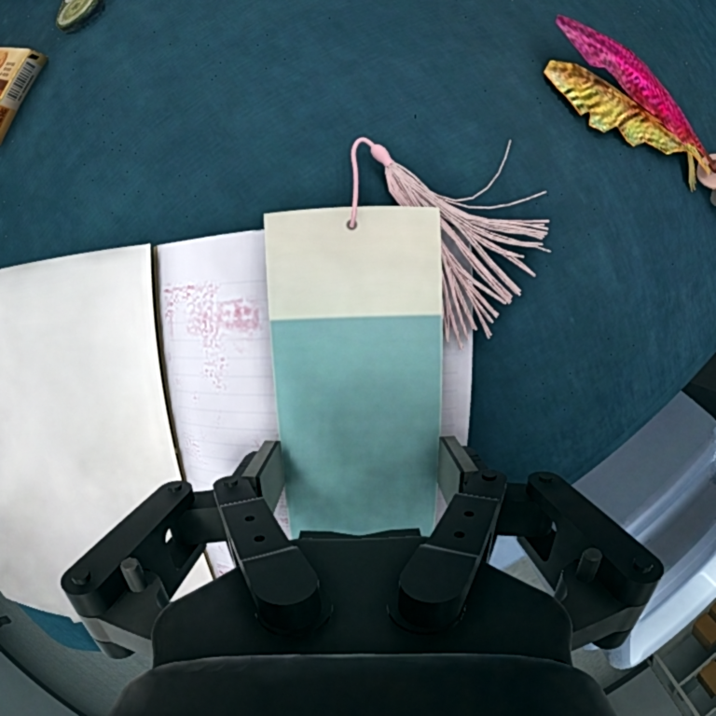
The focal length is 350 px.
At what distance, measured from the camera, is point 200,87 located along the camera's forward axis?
13.0 centimetres

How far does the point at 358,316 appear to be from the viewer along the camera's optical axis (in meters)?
0.14

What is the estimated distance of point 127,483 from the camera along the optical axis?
0.493 ft

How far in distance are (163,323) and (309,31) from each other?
6.64 inches

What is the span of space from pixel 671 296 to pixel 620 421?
87mm

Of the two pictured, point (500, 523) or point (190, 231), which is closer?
point (500, 523)

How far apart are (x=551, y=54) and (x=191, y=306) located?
0.793ft

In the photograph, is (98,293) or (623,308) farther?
(623,308)

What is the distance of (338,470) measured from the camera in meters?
0.15

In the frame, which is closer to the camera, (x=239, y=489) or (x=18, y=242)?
(x=239, y=489)

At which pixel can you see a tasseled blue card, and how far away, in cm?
(386, 263), 13.1 cm

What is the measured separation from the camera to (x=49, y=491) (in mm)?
125

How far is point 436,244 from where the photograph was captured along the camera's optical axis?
0.427 ft

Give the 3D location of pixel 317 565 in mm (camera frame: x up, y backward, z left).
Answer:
(-46, -69, 9)

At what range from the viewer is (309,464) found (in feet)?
0.48

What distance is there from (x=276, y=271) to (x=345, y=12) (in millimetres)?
152

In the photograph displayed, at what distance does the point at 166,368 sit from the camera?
0.15 m

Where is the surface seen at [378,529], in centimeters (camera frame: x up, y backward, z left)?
(-8.0, -15.1, -1.0)
